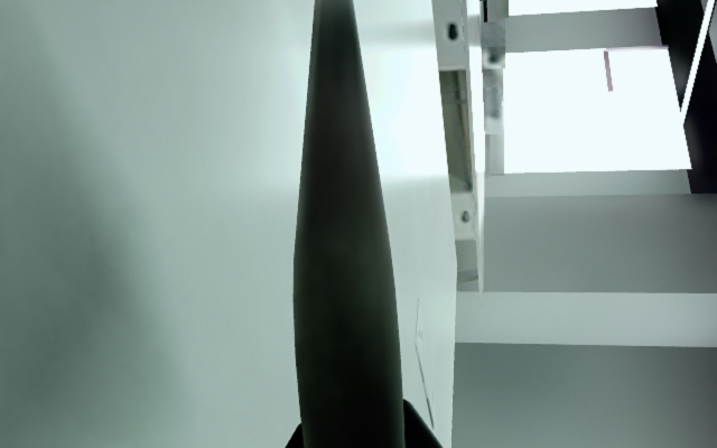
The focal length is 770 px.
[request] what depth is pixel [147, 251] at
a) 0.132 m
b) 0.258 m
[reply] b
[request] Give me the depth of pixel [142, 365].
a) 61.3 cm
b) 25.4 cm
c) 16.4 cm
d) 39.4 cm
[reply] b
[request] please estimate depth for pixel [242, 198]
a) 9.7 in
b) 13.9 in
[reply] b
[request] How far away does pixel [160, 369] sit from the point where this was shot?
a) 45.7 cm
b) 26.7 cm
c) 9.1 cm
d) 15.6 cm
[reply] b
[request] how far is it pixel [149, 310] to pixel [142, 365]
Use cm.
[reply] 1.8 cm
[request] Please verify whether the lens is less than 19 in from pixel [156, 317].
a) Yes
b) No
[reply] a
